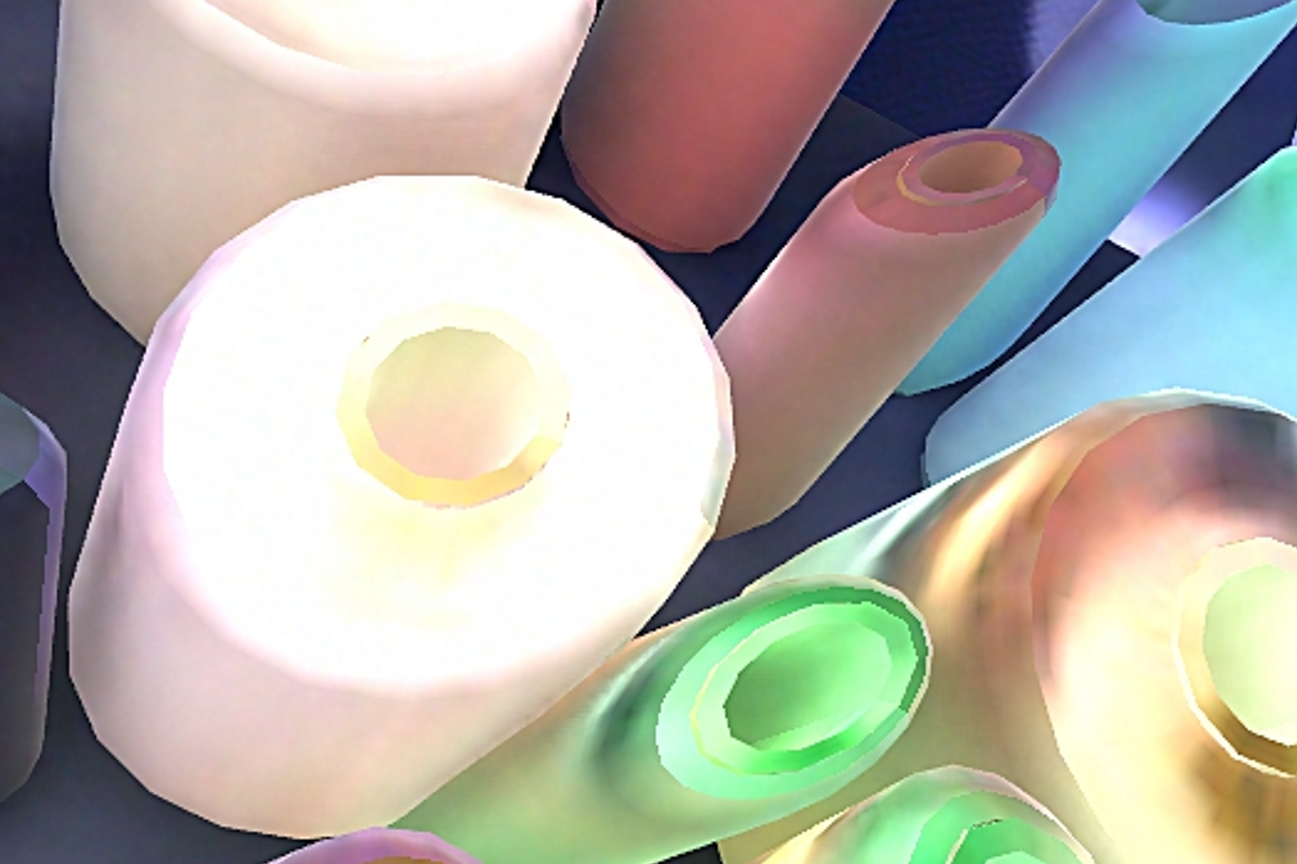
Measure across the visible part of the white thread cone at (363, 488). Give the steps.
True span: about 5.8 cm
Opposite edges: (174, 299), (567, 692)
Span in the image = sqrt((567 - 174)^2 + (692 - 299)^2) = 556 px
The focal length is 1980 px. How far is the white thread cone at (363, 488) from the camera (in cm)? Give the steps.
Distance from the camera = focal length * true span / span in the image = 1980 * 5.8 / 556 = 20.7 cm
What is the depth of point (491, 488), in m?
0.200
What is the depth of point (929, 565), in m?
0.235
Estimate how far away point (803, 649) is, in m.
0.218
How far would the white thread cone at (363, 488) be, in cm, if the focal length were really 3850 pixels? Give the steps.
Distance from the camera = focal length * true span / span in the image = 3850 * 5.8 / 556 = 40.2 cm
